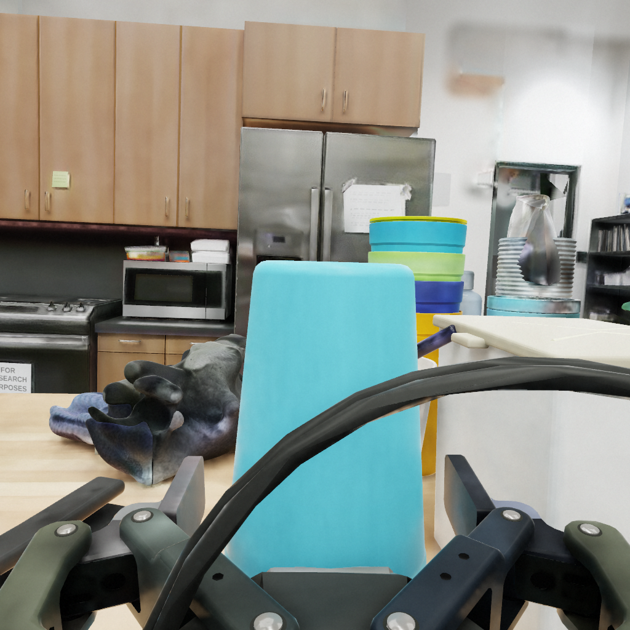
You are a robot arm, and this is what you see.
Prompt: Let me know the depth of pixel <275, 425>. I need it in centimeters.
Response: 16.3 cm

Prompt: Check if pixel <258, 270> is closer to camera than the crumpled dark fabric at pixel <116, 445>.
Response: yes

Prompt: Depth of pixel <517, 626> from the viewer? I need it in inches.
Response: 9.8 in

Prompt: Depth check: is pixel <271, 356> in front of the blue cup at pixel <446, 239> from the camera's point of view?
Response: yes

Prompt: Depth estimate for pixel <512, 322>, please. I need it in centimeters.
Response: 32.6 cm

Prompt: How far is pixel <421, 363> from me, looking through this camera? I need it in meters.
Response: 0.402 m

